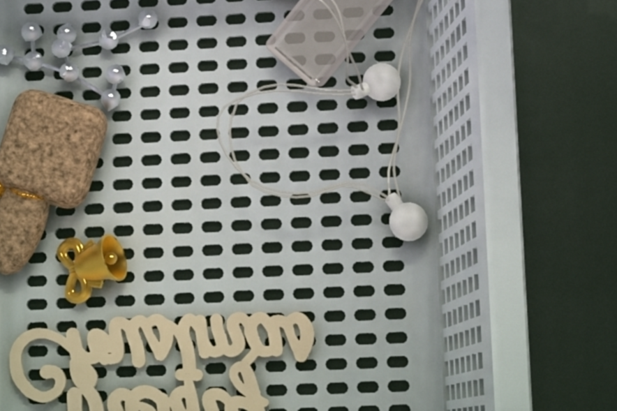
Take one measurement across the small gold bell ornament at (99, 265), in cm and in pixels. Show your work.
Real size ~ 2.6 cm
Edges: (69, 271), (126, 260)
Apparent size = sqrt((126 - 69)**2 + (271 - 260)**2) = 58 px
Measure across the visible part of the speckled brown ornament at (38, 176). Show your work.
Real size ~ 8.2 cm
Edges: (9, 274), (63, 97)
Apparent size = sqrt((63 - 9)**2 + (274 - 97)**2) = 185 px
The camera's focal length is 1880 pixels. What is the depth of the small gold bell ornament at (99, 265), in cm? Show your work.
Depth = focal length * real size / apparent size = 1880 * 2.6 / 58 = 84.3 cm
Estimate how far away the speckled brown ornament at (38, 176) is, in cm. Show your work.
Depth = focal length * real size / apparent size = 1880 * 8.2 / 185 = 83.3 cm
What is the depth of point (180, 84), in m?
0.855
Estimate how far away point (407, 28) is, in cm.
84.4
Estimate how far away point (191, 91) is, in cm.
85.3
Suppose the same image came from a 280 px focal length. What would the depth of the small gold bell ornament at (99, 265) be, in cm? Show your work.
Depth = focal length * real size / apparent size = 280 * 2.6 / 58 = 12.6 cm
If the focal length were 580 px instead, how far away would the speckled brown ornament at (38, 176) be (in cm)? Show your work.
Depth = focal length * real size / apparent size = 580 * 8.2 / 185 = 25.7 cm
